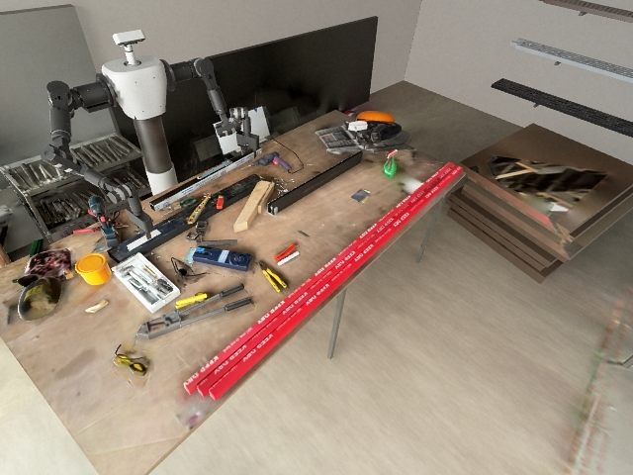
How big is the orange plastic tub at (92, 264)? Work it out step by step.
True size ≈ 15.1 cm
Edge pixels: (86, 254), (100, 283)
Size in pixels = sqrt((100 - 86)^2 + (283 - 254)^2) = 32 px
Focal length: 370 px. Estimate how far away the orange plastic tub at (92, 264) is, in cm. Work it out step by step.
Depth = focal length * true size / size in pixels = 370 * 15.1 / 32 = 174.6 cm
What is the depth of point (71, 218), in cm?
265.8
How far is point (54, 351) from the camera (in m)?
1.475
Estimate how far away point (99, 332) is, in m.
1.550
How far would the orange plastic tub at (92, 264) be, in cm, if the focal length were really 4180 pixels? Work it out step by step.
Depth = focal length * true size / size in pixels = 4180 * 15.1 / 32 = 1972.4 cm
